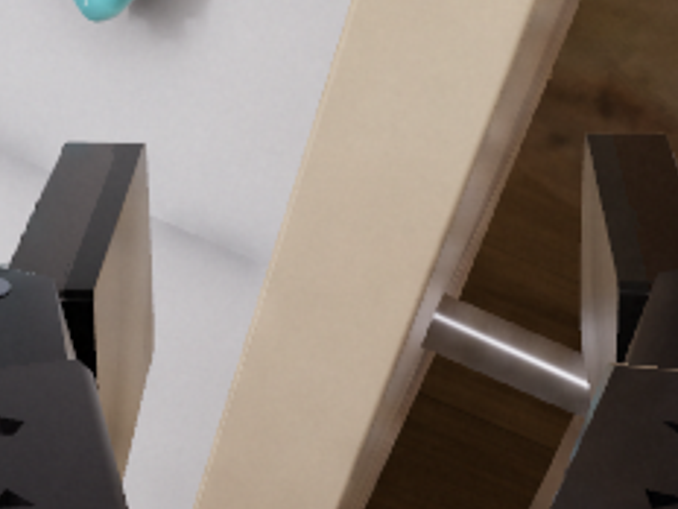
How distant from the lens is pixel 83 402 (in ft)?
0.398

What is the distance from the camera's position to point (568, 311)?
4.398 ft

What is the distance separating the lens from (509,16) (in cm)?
20.5

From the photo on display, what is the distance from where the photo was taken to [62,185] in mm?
177

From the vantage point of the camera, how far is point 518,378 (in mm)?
299

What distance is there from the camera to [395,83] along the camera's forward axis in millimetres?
216

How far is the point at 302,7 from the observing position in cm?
33.4

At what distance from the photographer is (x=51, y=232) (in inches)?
6.54

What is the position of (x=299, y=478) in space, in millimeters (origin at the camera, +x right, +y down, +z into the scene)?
(-5, 28, 261)

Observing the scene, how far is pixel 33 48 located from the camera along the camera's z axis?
0.359 metres
